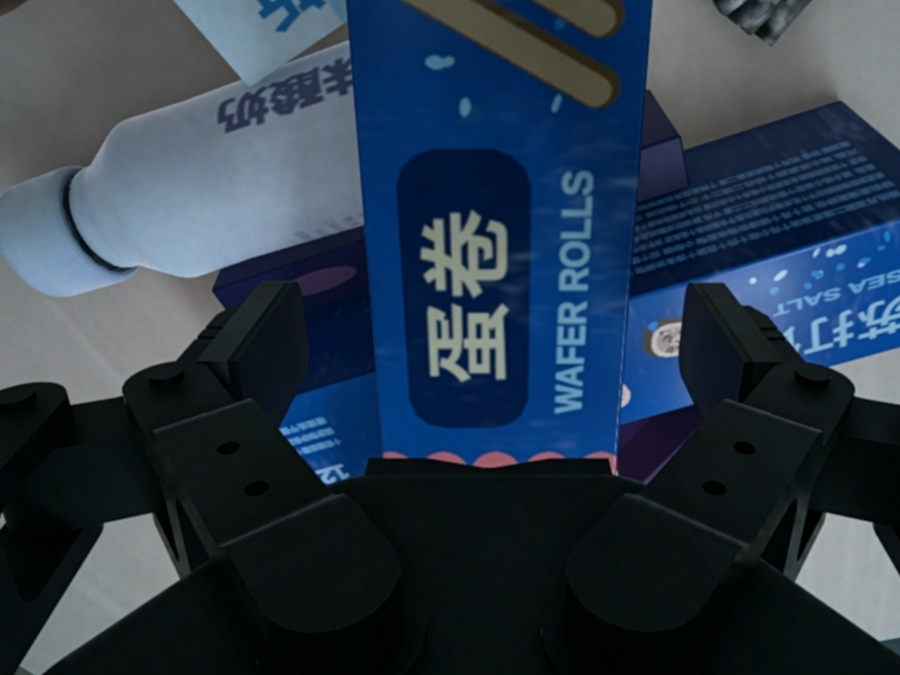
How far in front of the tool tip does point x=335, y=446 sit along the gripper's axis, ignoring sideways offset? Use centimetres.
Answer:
3.7 cm.
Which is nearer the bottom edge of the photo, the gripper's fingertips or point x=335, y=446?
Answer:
Point x=335, y=446.
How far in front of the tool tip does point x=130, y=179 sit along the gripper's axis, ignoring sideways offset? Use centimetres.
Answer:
3.8 cm.
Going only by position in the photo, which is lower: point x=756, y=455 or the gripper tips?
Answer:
Point x=756, y=455.
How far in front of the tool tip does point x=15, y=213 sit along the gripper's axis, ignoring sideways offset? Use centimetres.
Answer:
4.5 cm.
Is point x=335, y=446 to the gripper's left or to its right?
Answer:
Left.
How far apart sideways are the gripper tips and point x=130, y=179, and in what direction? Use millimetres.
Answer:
Left: 93 mm.
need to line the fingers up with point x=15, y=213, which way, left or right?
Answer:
Left.
